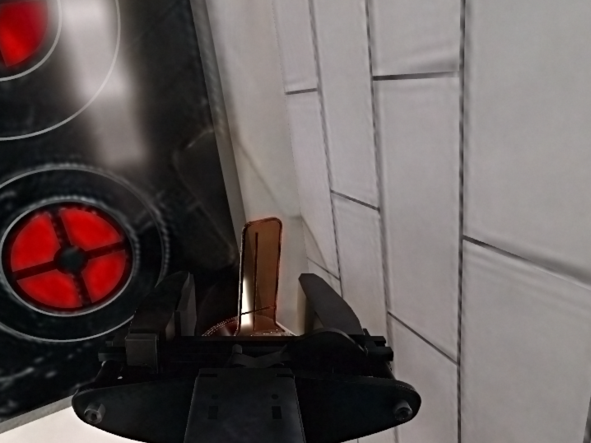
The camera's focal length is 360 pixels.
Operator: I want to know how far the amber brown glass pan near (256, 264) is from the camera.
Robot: The camera is separated from the amber brown glass pan near (256, 264) by 170 mm.
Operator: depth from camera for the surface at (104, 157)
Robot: In camera coordinates, the surface at (104, 157) has a depth of 157 mm.
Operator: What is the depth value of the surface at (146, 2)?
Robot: From the lens, the surface at (146, 2) is about 148 mm away.
